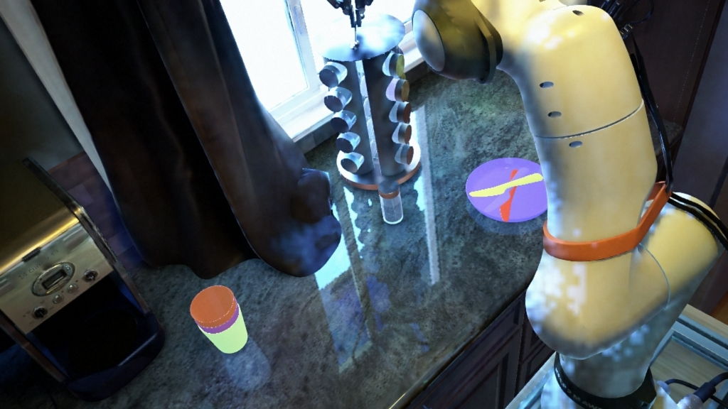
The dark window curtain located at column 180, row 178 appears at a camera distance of 1.086 m.
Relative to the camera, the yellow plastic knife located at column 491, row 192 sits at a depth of 1.191 m.
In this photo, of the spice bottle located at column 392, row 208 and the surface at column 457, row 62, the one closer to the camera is the surface at column 457, row 62.
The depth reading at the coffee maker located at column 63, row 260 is 0.859 m.
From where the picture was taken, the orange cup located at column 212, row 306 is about 1.031 m away.
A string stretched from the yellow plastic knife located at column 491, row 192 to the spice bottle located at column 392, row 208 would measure 0.210 m.
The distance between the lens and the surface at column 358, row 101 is 1.172 m.
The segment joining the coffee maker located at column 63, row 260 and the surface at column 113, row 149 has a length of 0.237 m.
